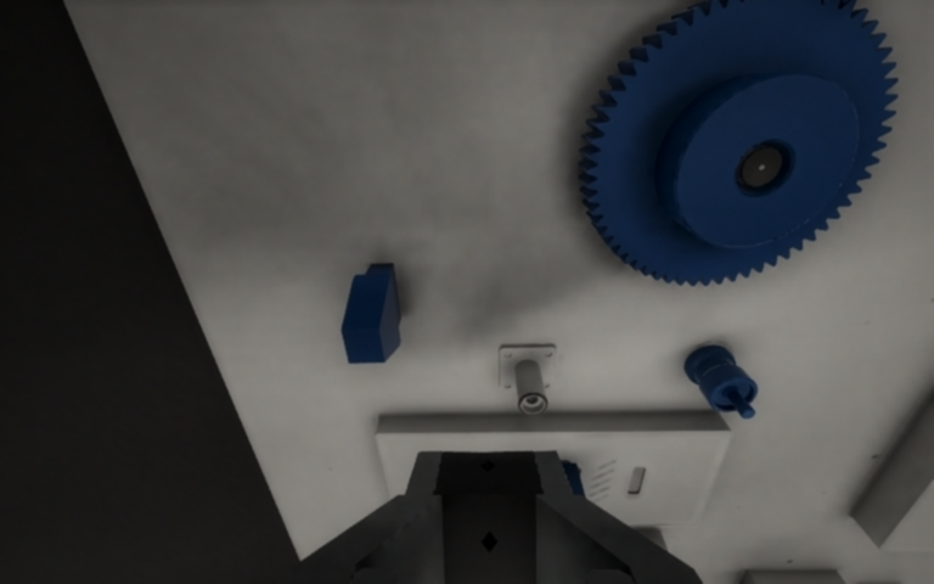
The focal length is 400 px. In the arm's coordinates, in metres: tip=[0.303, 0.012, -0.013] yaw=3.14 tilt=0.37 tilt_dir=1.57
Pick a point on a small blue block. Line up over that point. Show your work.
Small blue block: at (372, 293)
Going straight down, the gripper lands at: (485, 356)
Offset right in the image ≈ -0.027 m
Offset up in the image ≈ 0.032 m
Image right, in the arm's axes = (cos(yaw), sin(yaw)) = (cos(3.14), sin(3.14)) = (-1.000, 0.002)
Image up, in the arm's axes = (-sin(yaw), cos(yaw)) = (-0.002, -1.000)
Move = offset right · image right + offset up · image up = -0.027 · (-1.000, 0.002) + 0.032 · (-0.002, -1.000) = (0.027, -0.032) m
Target = tip + move = (0.303, 0.012) + (0.027, -0.032) = (0.330, -0.020) m
Length of the move = √(0.027² + (-0.032)²) = 0.042 m
Lined up before moving (within 0.02 m)? 0.042 ≥ 0.02, so no
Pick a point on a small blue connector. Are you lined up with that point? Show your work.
Small blue connector: at (699, 365)
Going straight down, the gripper lands at: (485, 356)
Offset right in the image ≈ 0.065 m
Offset up in the image ≈ -0.001 m
Image right, in the arm's axes = (cos(yaw), sin(yaw)) = (cos(3.14), sin(3.14)) = (-1.000, 0.002)
Image up, in the arm's axes = (-sin(yaw), cos(yaw)) = (-0.002, -1.000)
Move = offset right · image right + offset up · image up = 0.065 · (-1.000, 0.002) + (-0.001) · (-0.002, -1.000) = (-0.065, 0.001) m
Target = tip + move = (0.303, 0.012) + (-0.065, 0.001) = (0.238, 0.013) m
Length of the move = √((-0.065)² + 0.001²) = 0.065 m
Lined up (within 0.02 m)? 0.065 ≥ 0.02, so no
